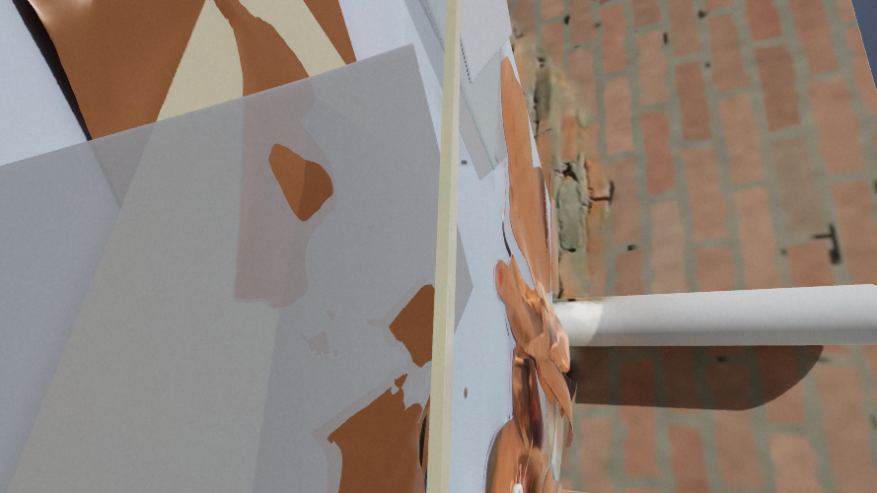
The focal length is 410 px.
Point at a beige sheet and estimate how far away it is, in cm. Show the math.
Pixel: (219, 78)
Edge pixels: (181, 58), (242, 83)
Span in the image = √((242 - 181)² + (83 - 58)²) = 66 px
True span ≈ 1.7 cm
Distance = focal length · true span / span in the image = 410 · 1.7 / 66 = 10.6 cm
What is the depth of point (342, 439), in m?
0.143
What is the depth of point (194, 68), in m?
0.102
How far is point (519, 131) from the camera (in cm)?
52.0
